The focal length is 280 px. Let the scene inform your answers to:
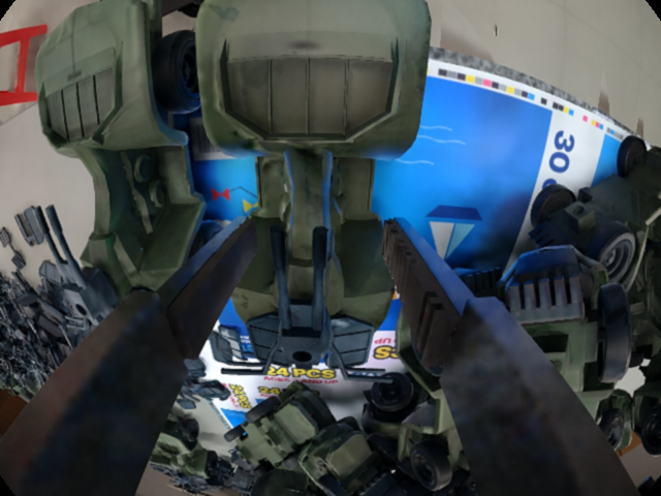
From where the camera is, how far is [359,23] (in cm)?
6.4

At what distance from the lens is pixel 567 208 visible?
0.13 meters

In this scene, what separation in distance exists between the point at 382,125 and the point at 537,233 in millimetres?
143

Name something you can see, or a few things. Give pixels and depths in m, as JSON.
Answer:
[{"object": "green toy truck", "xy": [283, 414], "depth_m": 0.245}, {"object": "loose panel", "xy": [18, 260], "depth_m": 0.201}]

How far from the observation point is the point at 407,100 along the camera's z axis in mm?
78

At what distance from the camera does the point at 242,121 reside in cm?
7.9

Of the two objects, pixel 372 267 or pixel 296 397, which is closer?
pixel 372 267

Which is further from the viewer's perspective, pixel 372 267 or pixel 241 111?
pixel 372 267

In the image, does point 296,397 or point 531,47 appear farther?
point 531,47

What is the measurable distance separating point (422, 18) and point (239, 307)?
5.66 inches

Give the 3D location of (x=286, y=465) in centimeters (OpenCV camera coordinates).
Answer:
(-4.5, 22.4, 22.1)

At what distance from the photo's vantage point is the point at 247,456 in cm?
28.7

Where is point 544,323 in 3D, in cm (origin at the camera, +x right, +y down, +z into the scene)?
(9.3, 3.3, 9.1)

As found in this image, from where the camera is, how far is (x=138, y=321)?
3.3 cm

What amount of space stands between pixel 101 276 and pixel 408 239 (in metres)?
0.13

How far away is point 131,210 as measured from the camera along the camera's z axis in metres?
0.12

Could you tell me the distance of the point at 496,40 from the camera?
0.60m

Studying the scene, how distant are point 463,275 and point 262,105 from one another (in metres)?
0.15
